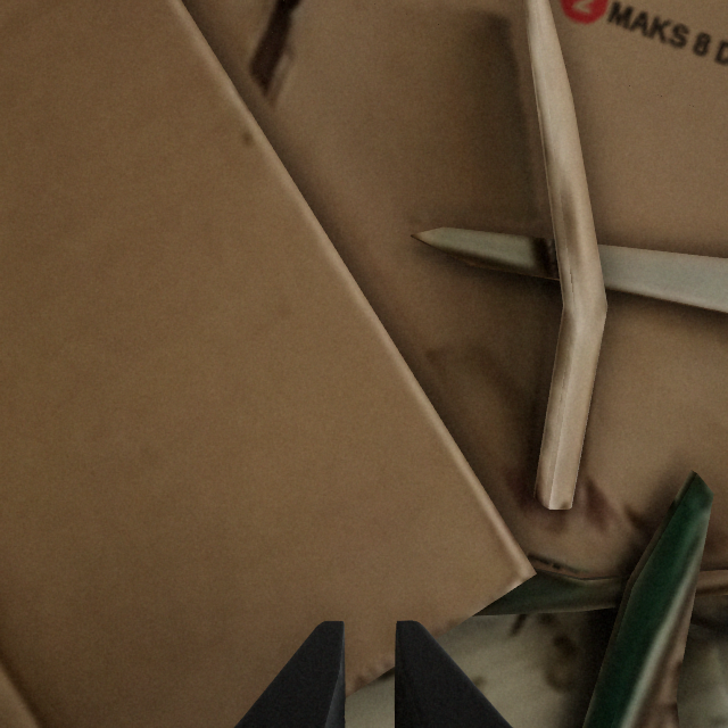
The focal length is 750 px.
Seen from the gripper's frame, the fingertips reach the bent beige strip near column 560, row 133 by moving 0.029 m to the right, 0.064 m up and 0.038 m forward.
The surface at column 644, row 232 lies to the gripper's right.
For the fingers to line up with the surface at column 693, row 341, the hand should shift 0.056 m to the right.
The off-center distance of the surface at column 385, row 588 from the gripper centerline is 0.003 m to the right.
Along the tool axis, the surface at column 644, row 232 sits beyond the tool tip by 0.051 m.
